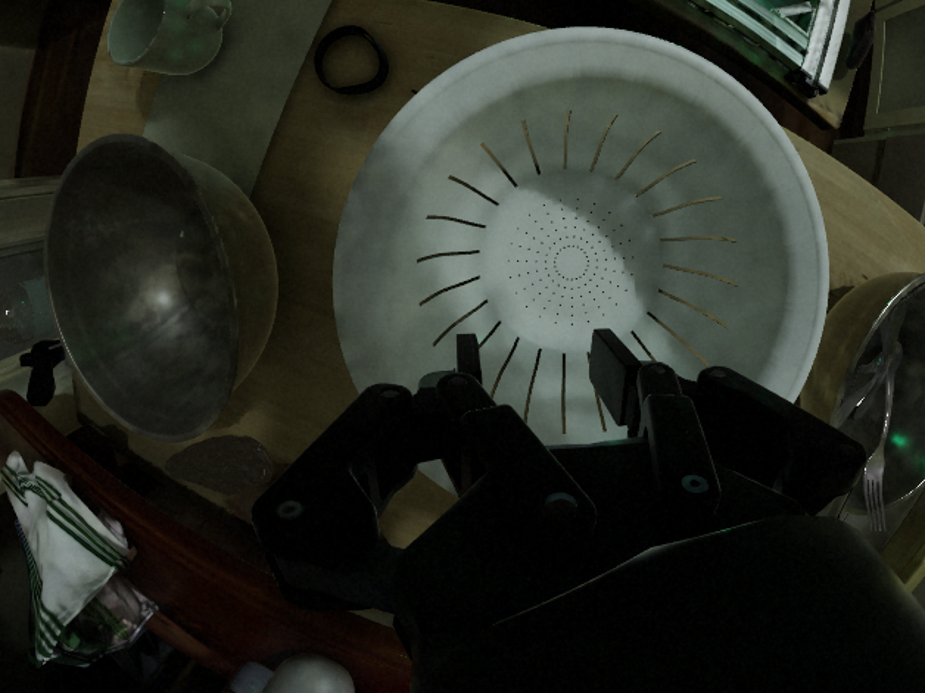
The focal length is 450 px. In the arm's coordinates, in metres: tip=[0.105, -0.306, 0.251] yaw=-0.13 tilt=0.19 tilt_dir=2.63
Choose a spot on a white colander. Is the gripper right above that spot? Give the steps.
White colander: at (604, 247)
Where the gripper would land: (532, 270)
Offset right in the picture: about 0.058 m
Offset up in the picture: about 0.020 m
Picture right, in the arm's axes = (cos(yaw), sin(yaw)) = (cos(-0.13), sin(-0.13)) = (0.992, -0.130)
Picture up, in the arm's axes = (-sin(yaw), cos(yaw)) = (0.130, 0.992)
Move = offset right * picture right + offset up * picture up = 0.058 * (0.992, -0.130) + 0.020 * (0.130, 0.992) = (0.060, 0.012) m
Goal = tip + move = (0.105, -0.306) + (0.060, 0.012) = (0.165, -0.294) m
Distance to move = sqrt(0.060^2 + 0.012^2) = 0.061 m
Lined up (within 0.02 m)? 0.061 >= 0.02, so no
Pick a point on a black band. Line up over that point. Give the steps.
Black band: at (382, 69)
Where the gripper would land: (532, 270)
Offset right in the picture: about -0.115 m
Offset up in the picture: about 0.171 m
Picture right, in the arm's axes = (cos(yaw), sin(yaw)) = (cos(-0.13), sin(-0.13)) = (0.992, -0.130)
Picture up, in the arm's axes = (-sin(yaw), cos(yaw)) = (0.130, 0.992)
Move = offset right * picture right + offset up * picture up = -0.115 * (0.992, -0.130) + 0.171 * (0.130, 0.992) = (-0.092, 0.185) m
Goal = tip + move = (0.105, -0.306) + (-0.092, 0.185) = (0.013, -0.121) m
Distance to move = sqrt((-0.092)^2 + 0.185^2) = 0.207 m
Lined up to begin with (within 0.02 m)? 0.207 >= 0.02, so no
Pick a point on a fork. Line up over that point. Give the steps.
Fork: at (874, 470)
Where the gripper would land: (532, 270)
Offset right in the picture: about 0.334 m
Offset up in the picture: about -0.155 m
Picture right, in the arm's axes = (cos(yaw), sin(yaw)) = (cos(-0.13), sin(-0.13)) = (0.992, -0.130)
Picture up, in the arm's axes = (-sin(yaw), cos(yaw)) = (0.130, 0.992)
Move = offset right * picture right + offset up * picture up = 0.334 * (0.992, -0.130) + (-0.155) * (0.130, 0.992) = (0.311, -0.197) m
Goal = tip + move = (0.105, -0.306) + (0.311, -0.197) = (0.416, -0.503) m
Distance to move = sqrt(0.311^2 + (-0.197)^2) = 0.368 m
Lined up to begin with (within 0.02 m)? 0.368 >= 0.02, so no
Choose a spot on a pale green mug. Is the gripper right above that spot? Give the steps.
Pale green mug: at (183, 22)
Where the gripper would land: (532, 270)
Offset right in the picture: about -0.276 m
Offset up in the picture: about 0.236 m
Picture right, in the arm's axes = (cos(yaw), sin(yaw)) = (cos(-0.13), sin(-0.13)) = (0.992, -0.130)
Picture up, in the arm's axes = (-sin(yaw), cos(yaw)) = (0.130, 0.992)
Move = offset right * picture right + offset up * picture up = -0.276 * (0.992, -0.130) + 0.236 * (0.130, 0.992) = (-0.243, 0.270) m
Goal = tip + move = (0.105, -0.306) + (-0.243, 0.270) = (-0.138, -0.036) m
Distance to move = sqrt((-0.243)^2 + 0.270^2) = 0.363 m
Lined up (within 0.02 m)? 0.363 >= 0.02, so no
